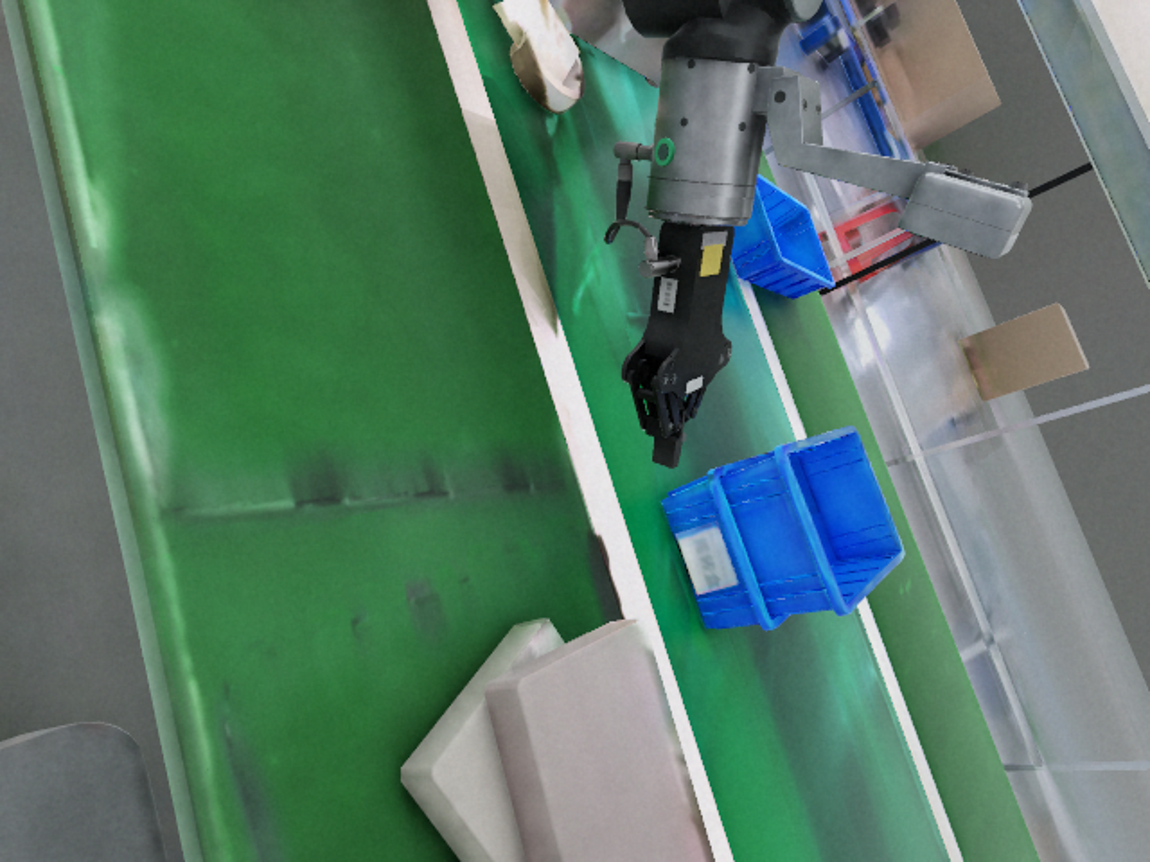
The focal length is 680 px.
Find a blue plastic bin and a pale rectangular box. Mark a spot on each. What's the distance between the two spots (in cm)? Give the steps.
Blue plastic bin: at (793, 518), depth ≈ 53.2 cm
Pale rectangular box: at (608, 686), depth ≈ 39.9 cm
Difference in the image plane ≈ 17.1 cm
Depth difference = 53.2 − 39.9 = 13.3 cm
Distance = √(difference in the image plane² + depth difference²) = √(17.1² + 13.3²) = 21.7 cm
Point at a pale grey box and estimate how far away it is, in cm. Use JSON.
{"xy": [442, 787], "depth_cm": 33.3}
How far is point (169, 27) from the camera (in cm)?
39.4
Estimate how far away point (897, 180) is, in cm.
30.3
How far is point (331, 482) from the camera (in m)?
0.376
